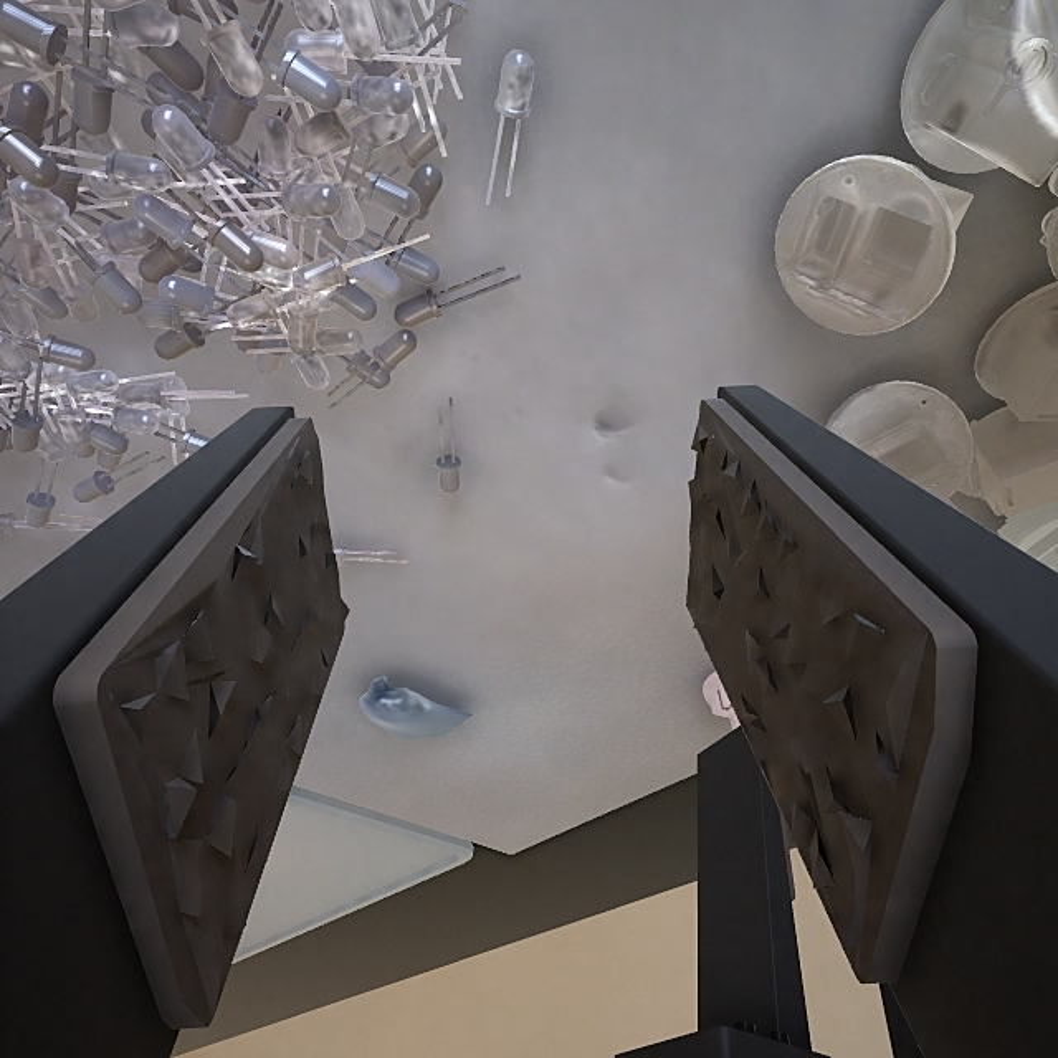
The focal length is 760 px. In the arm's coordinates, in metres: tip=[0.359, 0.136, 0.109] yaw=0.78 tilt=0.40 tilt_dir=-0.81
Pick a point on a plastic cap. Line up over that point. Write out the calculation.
Plastic cap: pixel (885, 225)
Where the gripper would land: (500, 199)
Offset right in the picture ~ 0.070 m
Offset up in the picture ~ -0.006 m
Picture right, in the arm's axes = (cos(yaw), sin(yaw)) = (cos(0.78), sin(0.78)) = (0.711, 0.703)
Picture up, in the arm's axes = (-sin(yaw), cos(yaw)) = (-0.703, 0.711)
Move = offset right * picture right + offset up * picture up = 0.070 * (0.711, 0.703) + (-0.006) * (-0.703, 0.711) = (0.054, 0.045) m
Target = tip + move = (0.359, 0.136) + (0.054, 0.045) = (0.413, 0.181) m
Distance to move = sqrt(0.054**2 + 0.045**2) = 0.070 m
Already lined up (within 0.02 m)? 0.070 >= 0.02, so no
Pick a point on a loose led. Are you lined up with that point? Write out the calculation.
Loose led: pixel (516, 76)
Where the gripper would land: (500, 199)
Offset right in the picture ~ 0.003 m
Offset up in the picture ~ 0.021 m
Picture right, in the arm's axes = (cos(yaw), sin(yaw)) = (cos(0.78), sin(0.78)) = (0.711, 0.703)
Picture up, in the arm's axes = (-sin(yaw), cos(yaw)) = (-0.703, 0.711)
Move = offset right * picture right + offset up * picture up = 0.003 * (0.711, 0.703) + 0.021 * (-0.703, 0.711) = (-0.013, 0.017) m
Target = tip + move = (0.359, 0.136) + (-0.013, 0.017) = (0.346, 0.153) m
Distance to move = sqrt((-0.013)**2 + 0.017**2) = 0.021 m
Lined up (within 0.02 m)? 0.021 >= 0.02, so no
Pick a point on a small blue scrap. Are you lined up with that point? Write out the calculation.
Small blue scrap: pixel (409, 714)
Where the gripper would land: (500, 199)
Offset right in the picture ~ -0.036 m
Offset up in the picture ~ -0.160 m
Picture right, in the arm's axes = (cos(yaw), sin(yaw)) = (cos(0.78), sin(0.78)) = (0.711, 0.703)
Picture up, in the arm's axes = (-sin(yaw), cos(yaw)) = (-0.703, 0.711)
Move = offset right * picture right + offset up * picture up = -0.036 * (0.711, 0.703) + (-0.160) * (-0.703, 0.711) = (0.087, -0.139) m
Target = tip + move = (0.359, 0.136) + (0.087, -0.139) = (0.446, -0.003) m
Distance to move = sqrt(0.087**2 + (-0.139)**2) = 0.164 m
Lined up (within 0.02 m)? 0.164 >= 0.02, so no
